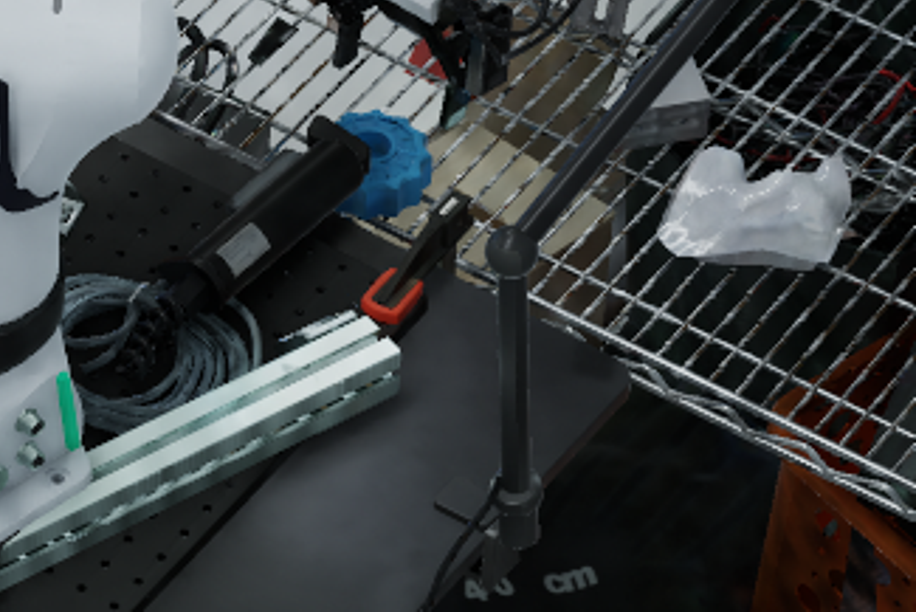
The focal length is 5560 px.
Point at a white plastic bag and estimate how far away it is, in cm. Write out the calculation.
Position in the image: (708, 224)
Opposite edges: (668, 202), (845, 214)
Size in pixels = sqrt((845 - 668)^2 + (214 - 202)^2) = 177 px
Actual size: about 12.0 cm
Distance = focal length * actual size / size in pixels = 5560 * 12.0 / 177 = 376.9 cm
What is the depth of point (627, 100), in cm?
339.3
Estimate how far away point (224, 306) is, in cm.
367.8
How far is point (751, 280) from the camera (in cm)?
401.0
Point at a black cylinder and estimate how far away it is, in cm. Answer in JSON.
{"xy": [286, 193], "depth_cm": 369.4}
